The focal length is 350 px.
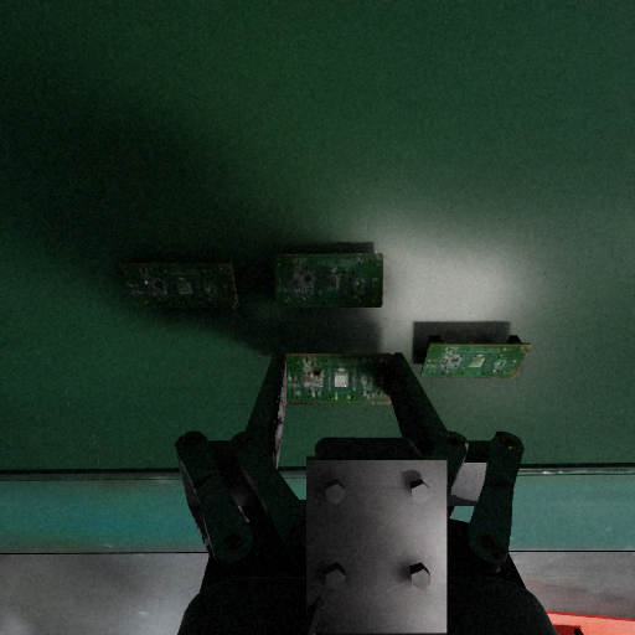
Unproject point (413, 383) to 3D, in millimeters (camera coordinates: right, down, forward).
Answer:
(45, 31, 167)

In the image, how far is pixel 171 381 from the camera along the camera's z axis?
9.03 inches

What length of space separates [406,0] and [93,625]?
527 millimetres

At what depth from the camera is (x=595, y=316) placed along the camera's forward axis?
0.21 m

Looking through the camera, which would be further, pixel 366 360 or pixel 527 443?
pixel 527 443

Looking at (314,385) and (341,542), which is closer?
(341,542)

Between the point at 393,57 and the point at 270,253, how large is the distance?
10.7 cm

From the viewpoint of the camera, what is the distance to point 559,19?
0.15 metres

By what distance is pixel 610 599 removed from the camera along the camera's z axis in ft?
1.04

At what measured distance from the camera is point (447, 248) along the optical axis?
0.19 m

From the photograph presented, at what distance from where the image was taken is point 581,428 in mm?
244

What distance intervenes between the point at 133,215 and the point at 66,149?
0.04 m

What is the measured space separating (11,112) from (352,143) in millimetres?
162

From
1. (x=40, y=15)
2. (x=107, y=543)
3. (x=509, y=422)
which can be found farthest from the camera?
(x=107, y=543)

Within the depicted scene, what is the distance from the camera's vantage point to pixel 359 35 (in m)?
0.15

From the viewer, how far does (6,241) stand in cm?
19.2

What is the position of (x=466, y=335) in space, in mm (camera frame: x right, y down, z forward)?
(91, 11, 215)
